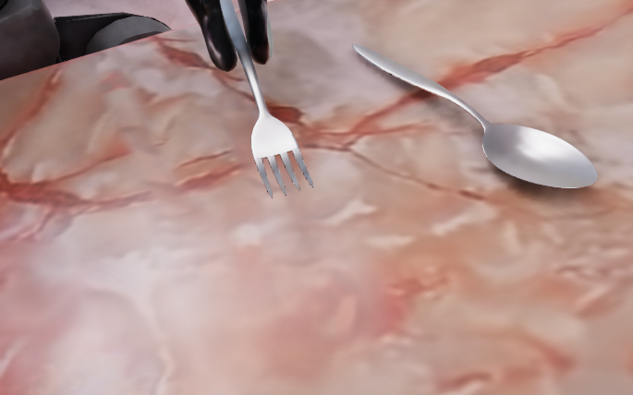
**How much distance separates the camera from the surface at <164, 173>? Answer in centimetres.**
42.5

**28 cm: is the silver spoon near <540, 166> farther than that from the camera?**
Yes

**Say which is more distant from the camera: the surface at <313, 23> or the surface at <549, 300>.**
surface at <313, 23>

